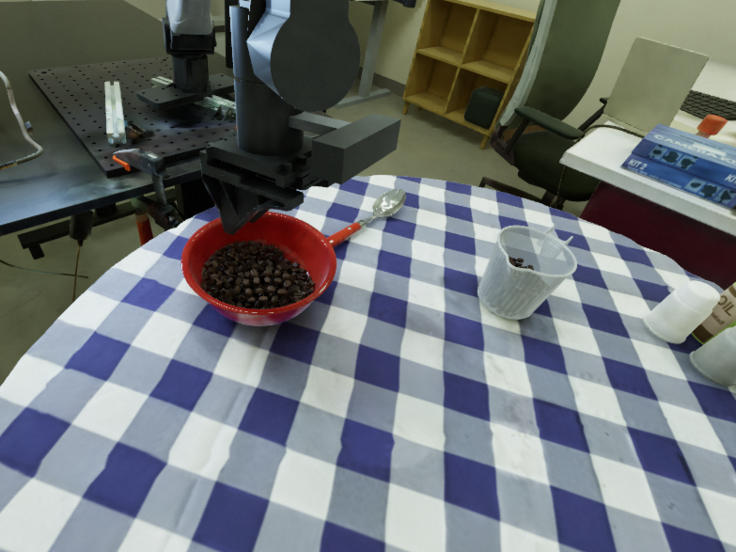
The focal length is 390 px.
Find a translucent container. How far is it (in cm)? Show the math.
Pixel: (536, 250)
Edges: (512, 318), (544, 231)
Size in the image = sqrt((544 - 512)^2 + (318 - 231)^2) = 93 px
True size ≈ 10.9 cm
Depth = focal length * true size / size in the image = 390 * 10.9 / 93 = 45.7 cm
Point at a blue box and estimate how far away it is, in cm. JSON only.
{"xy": [711, 164], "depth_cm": 75.3}
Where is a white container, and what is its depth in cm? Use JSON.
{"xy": [684, 308], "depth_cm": 44.0}
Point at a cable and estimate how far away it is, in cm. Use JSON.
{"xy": [9, 165], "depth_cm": 52.3}
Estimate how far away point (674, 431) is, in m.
0.376
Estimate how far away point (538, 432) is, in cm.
36.0
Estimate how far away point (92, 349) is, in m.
0.376
